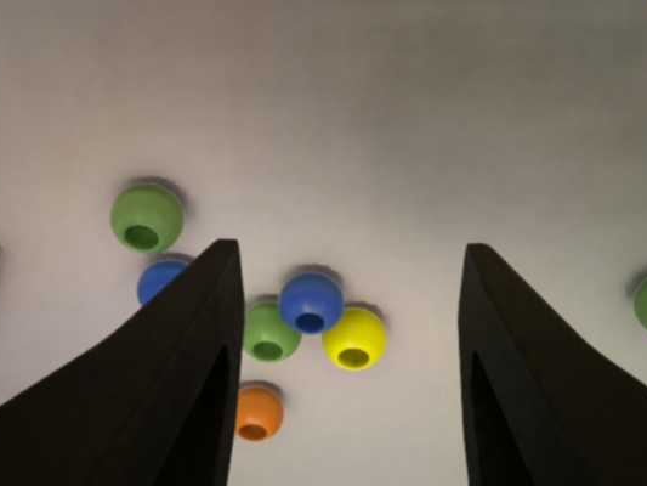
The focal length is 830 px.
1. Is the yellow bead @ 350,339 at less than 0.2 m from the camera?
no
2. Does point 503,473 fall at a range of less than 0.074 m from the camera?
no
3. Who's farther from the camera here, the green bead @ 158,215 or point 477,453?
Probably the green bead @ 158,215.
